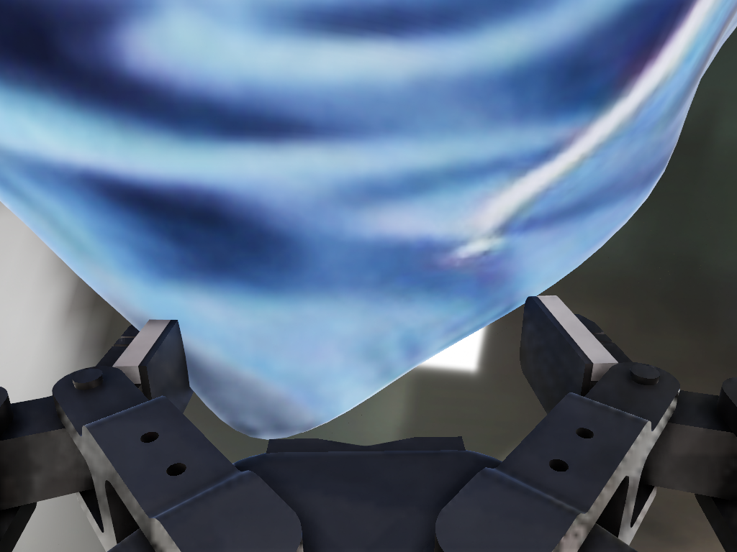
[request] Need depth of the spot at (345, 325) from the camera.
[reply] ~13.6 cm.
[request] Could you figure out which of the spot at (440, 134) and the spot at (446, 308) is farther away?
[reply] The spot at (446, 308).
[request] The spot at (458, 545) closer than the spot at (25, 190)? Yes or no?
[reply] Yes.
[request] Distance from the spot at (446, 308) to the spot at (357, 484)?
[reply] ~6.9 cm.
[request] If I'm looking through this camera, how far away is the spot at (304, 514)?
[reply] ~7.5 cm.
